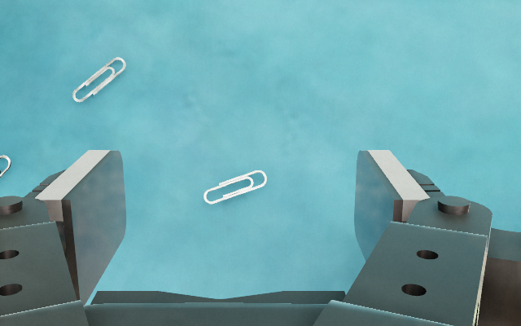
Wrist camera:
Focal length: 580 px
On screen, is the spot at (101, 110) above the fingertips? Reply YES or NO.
YES
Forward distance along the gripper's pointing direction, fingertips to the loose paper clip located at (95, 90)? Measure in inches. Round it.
5 inches
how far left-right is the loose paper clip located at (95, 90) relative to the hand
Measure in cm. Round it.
7 centimeters to the left
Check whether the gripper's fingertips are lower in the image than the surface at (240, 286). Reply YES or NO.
NO
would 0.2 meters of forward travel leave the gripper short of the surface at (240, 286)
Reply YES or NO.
NO
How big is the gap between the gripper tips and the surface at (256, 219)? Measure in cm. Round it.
11 centimeters
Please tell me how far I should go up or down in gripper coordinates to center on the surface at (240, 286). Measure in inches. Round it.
3 inches down
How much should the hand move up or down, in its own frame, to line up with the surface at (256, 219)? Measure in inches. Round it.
2 inches down
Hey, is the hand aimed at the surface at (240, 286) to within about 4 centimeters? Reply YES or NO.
NO
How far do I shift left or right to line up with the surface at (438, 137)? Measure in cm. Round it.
8 centimeters to the right
